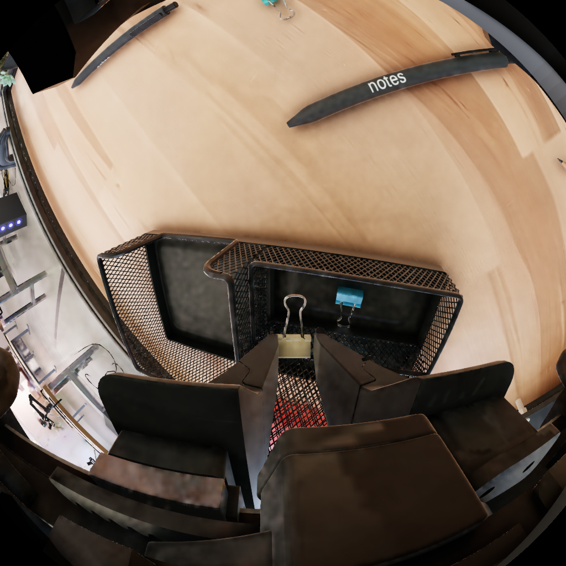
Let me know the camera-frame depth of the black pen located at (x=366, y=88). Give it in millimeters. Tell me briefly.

I'd estimate 87 millimetres.

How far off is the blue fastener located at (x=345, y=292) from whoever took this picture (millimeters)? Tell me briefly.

Close to 138 millimetres.

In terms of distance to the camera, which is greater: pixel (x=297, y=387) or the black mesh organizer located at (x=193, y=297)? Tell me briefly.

The black mesh organizer located at (x=193, y=297) is more distant.

